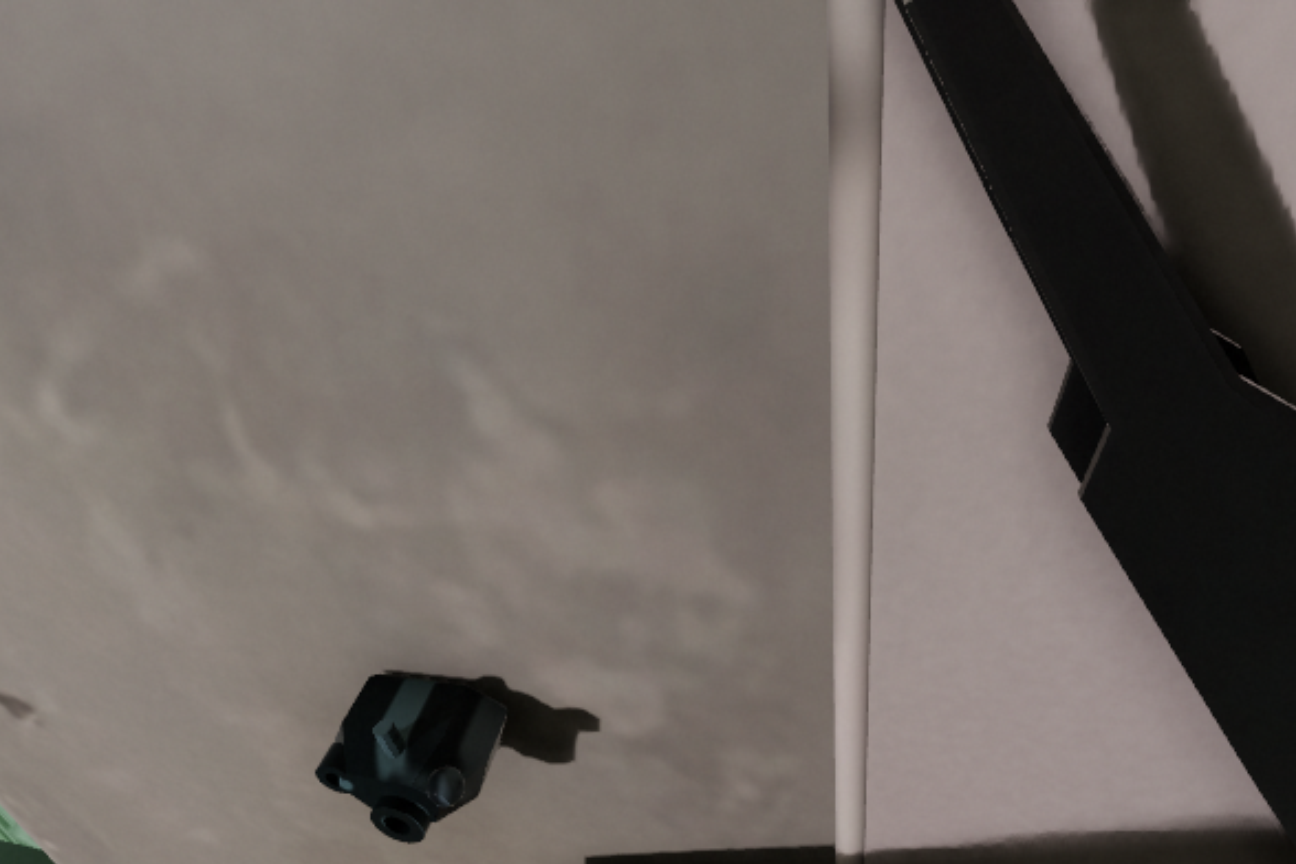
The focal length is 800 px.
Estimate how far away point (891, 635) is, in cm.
6.3
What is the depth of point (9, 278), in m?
0.070
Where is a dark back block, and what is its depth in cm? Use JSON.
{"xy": [406, 785], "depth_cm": 7.8}
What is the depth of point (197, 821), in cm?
12.9
